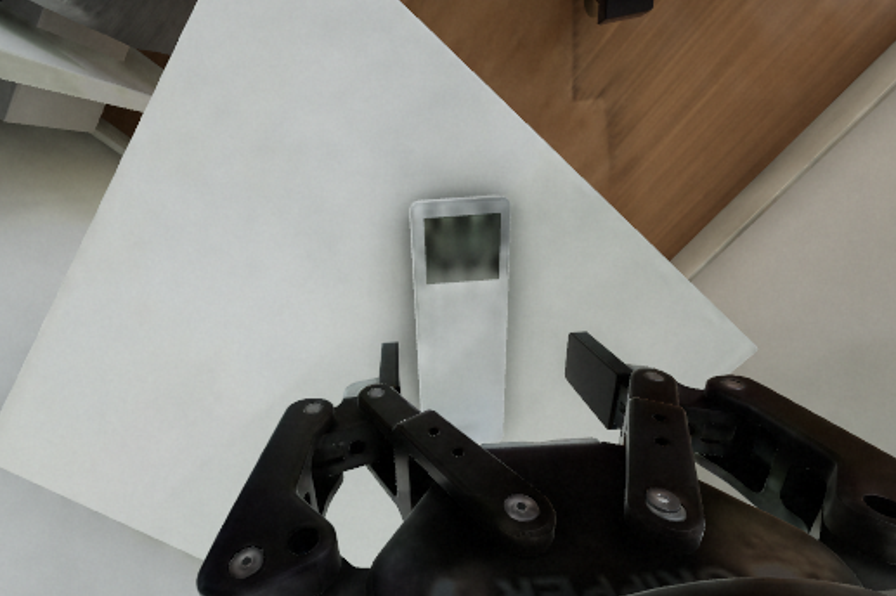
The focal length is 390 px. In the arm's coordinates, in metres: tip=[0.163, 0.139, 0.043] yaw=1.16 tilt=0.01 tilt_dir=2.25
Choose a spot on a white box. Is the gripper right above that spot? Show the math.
White box: pixel (461, 246)
Spot straight below the gripper: (474, 339)
Offset right in the picture ≈ -0.006 m
Offset up in the picture ≈ 0.043 m
Picture right, in the arm's axes = (cos(yaw), sin(yaw)) = (cos(1.16), sin(1.16)) = (0.399, 0.917)
Picture up, in the arm's axes = (-sin(yaw), cos(yaw)) = (-0.917, 0.399)
Move = offset right × picture right + offset up × picture up = -0.006 × (0.399, 0.917) + 0.043 × (-0.917, 0.399) = (-0.042, 0.012) m
Target = tip + move = (0.163, 0.139) + (-0.042, 0.012) = (0.121, 0.151) m
Length of the move = √((-0.042)² + 0.012²) = 0.044 m
Lined up (within 0.02 m)? 0.044 ≥ 0.02, so no
